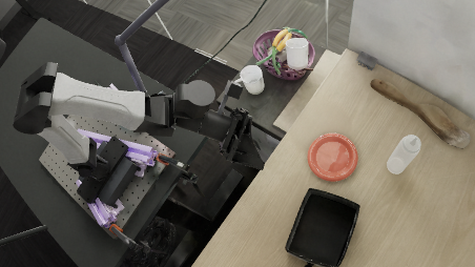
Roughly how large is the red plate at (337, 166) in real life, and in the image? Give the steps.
Physical span ≈ 13.4 cm
Edge pixels: (314, 139), (349, 175)
Apparent span = √((349 - 314)² + (175 - 139)²) = 50 px
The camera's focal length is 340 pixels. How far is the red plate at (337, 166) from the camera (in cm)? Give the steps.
Distance = focal length × physical span / apparent span = 340 × 13.4 / 50 = 91.1 cm
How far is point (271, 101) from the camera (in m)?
1.122
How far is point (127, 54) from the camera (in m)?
0.878
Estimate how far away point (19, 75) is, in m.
1.214
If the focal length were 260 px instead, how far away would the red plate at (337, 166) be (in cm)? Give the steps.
Distance = focal length × physical span / apparent span = 260 × 13.4 / 50 = 69.7 cm
